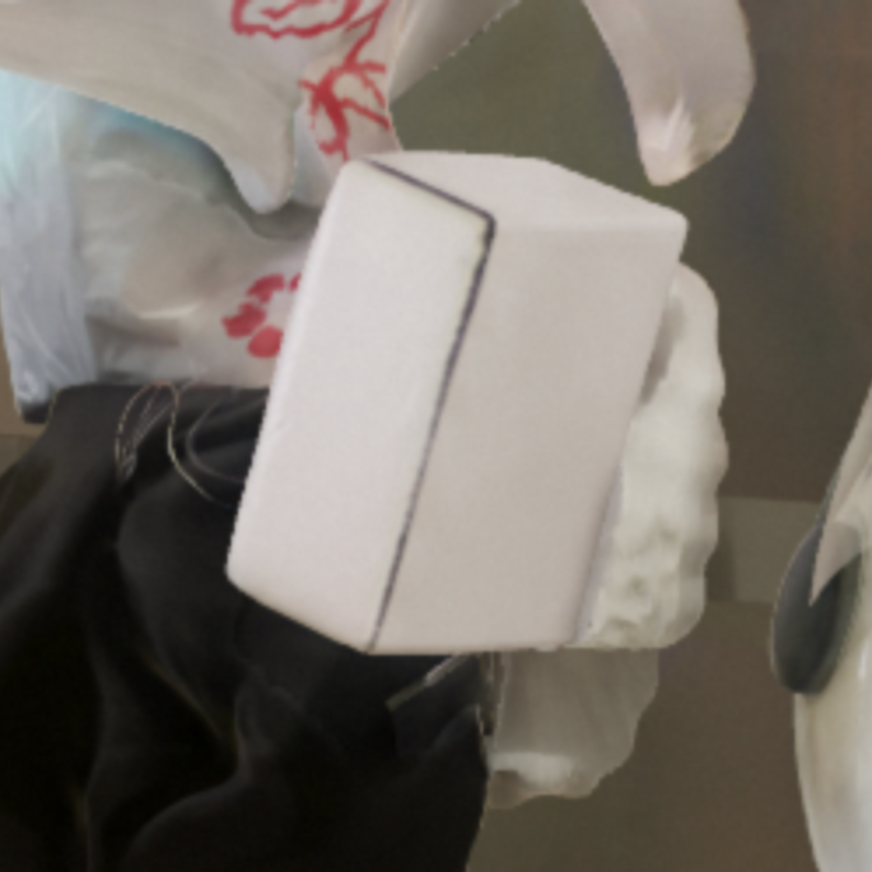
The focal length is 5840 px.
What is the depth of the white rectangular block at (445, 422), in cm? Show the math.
Physical size ≈ 13.8 cm
Edge pixels: (381, 654), (520, 158)
Apparent size = sqrt((520 - 381)^2 + (654 - 158)^2) = 515 px
Depth = focal length * physical size / apparent size = 5840 * 13.8 / 515 = 156.5 cm
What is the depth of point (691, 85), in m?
1.590
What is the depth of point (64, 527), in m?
1.575
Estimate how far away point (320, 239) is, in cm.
151.8
